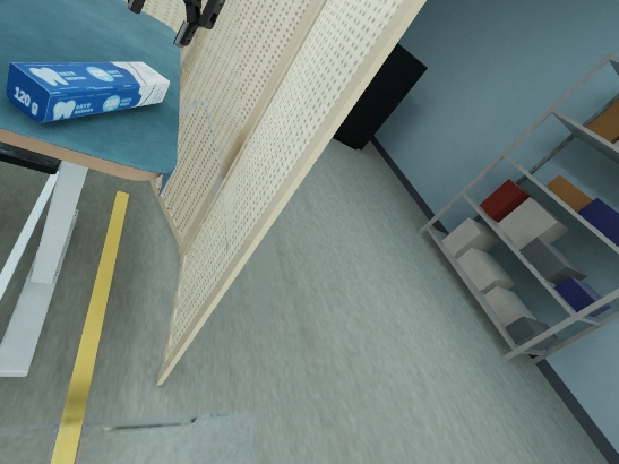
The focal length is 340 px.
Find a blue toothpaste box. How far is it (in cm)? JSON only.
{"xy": [29, 80], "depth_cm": 38.2}
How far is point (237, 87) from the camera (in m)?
1.117
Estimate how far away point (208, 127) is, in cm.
122.7
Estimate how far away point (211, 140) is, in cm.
121.6
